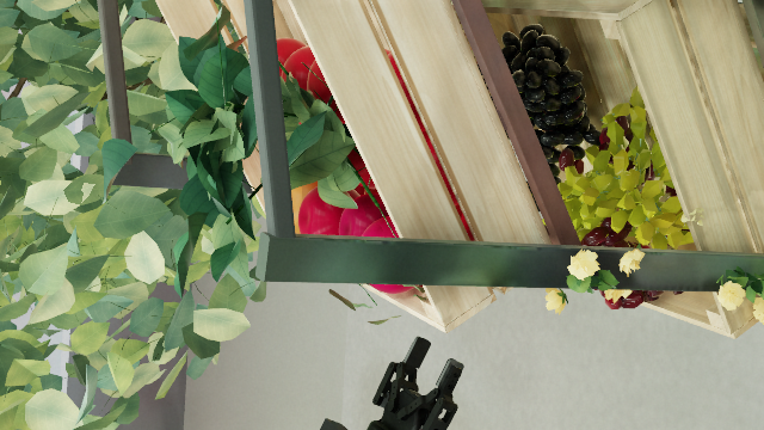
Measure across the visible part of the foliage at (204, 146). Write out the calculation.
Actual span: about 25.0 cm
Edges: (193, 38), (218, 281)
Span in the image = sqrt((218 - 193)^2 + (281 - 38)^2) = 244 px
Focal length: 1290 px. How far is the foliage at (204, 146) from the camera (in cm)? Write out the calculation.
Distance = focal length * actual span / span in the image = 1290 * 25.0 / 244 = 132.2 cm
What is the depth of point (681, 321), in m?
2.770
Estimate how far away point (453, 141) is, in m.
1.196
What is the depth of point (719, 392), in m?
2.655
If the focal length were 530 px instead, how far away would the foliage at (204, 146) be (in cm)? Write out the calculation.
Distance = focal length * actual span / span in the image = 530 * 25.0 / 244 = 54.3 cm
